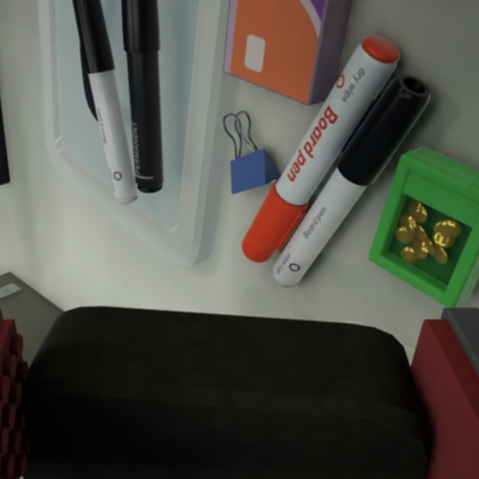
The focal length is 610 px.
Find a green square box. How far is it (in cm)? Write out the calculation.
Position in the image: (448, 256)
Endpoints: (408, 284), (463, 164)
Span in pixels = sqrt((463 - 408)**2 + (284 - 164)**2) = 132 px
Actual span ~ 5.5 cm
Distance from the camera = focal length * actual span / span in pixels = 610 * 5.5 / 132 = 25.4 cm
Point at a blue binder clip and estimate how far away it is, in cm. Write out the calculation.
Position in the image: (252, 165)
Endpoints: (235, 114), (257, 186)
Span in pixels = sqrt((257 - 235)**2 + (186 - 114)**2) = 75 px
Actual span ~ 4.0 cm
Distance from the camera = focal length * actual span / span in pixels = 610 * 4.0 / 75 = 32.5 cm
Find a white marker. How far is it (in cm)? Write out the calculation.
Position in the image: (105, 92)
Endpoints: (101, 72), (127, 203)
Span in pixels = sqrt((127 - 101)**2 + (203 - 72)**2) = 134 px
Actual span ~ 8.5 cm
Distance from the camera = focal length * actual span / span in pixels = 610 * 8.5 / 134 = 38.7 cm
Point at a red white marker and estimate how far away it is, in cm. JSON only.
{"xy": [304, 169], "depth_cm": 28.5}
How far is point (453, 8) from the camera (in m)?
0.23
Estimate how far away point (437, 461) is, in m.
0.08
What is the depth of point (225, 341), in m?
0.09
